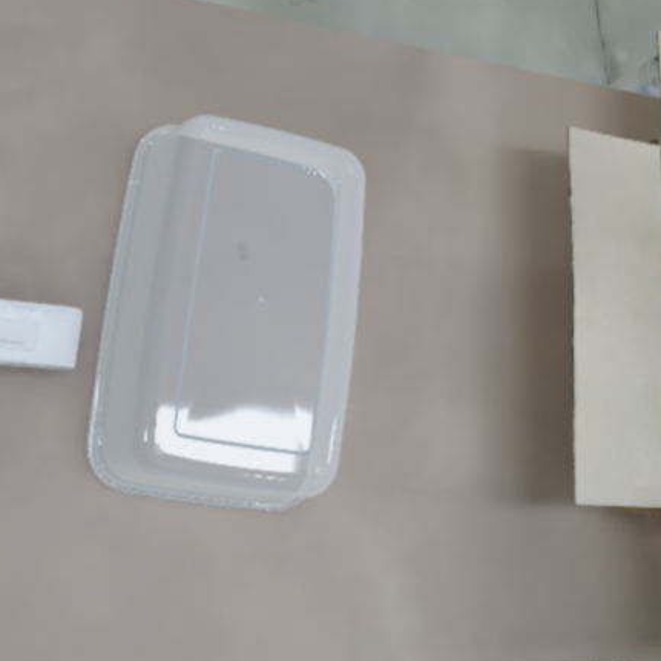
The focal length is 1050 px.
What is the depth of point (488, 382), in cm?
102.4
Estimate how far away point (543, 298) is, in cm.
106.9
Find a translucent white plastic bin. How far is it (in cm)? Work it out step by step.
Position in the image: (263, 263)
Opposite edges: (204, 502), (258, 125)
Size in the image = sqrt((258 - 204)**2 + (502 - 125)**2) = 381 px
Actual size ~ 31.4 cm
Distance from the camera = focal length * actual size / size in the image = 1050 * 31.4 / 381 = 86.5 cm
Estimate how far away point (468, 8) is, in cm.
224.1
